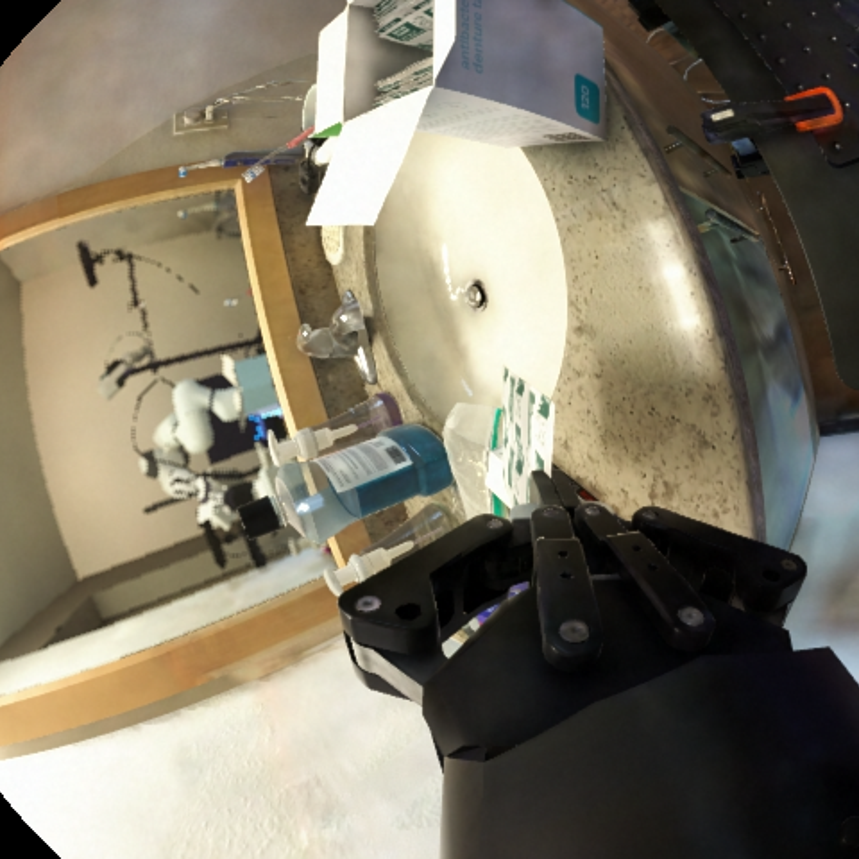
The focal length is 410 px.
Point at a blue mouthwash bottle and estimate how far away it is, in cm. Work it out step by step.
Position in the image: (399, 471)
Edge pixels: (276, 513), (447, 452)
Apparent size = sqrt((447 - 276)^2 + (513 - 452)^2) = 182 px
True size: about 21.6 cm
Distance from the camera = focal length * true size / apparent size = 410 * 21.6 / 182 = 48.7 cm
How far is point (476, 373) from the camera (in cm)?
61.4
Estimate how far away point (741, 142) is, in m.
0.204
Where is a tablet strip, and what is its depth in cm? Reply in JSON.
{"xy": [534, 426], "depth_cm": 17.8}
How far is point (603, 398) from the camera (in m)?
0.308
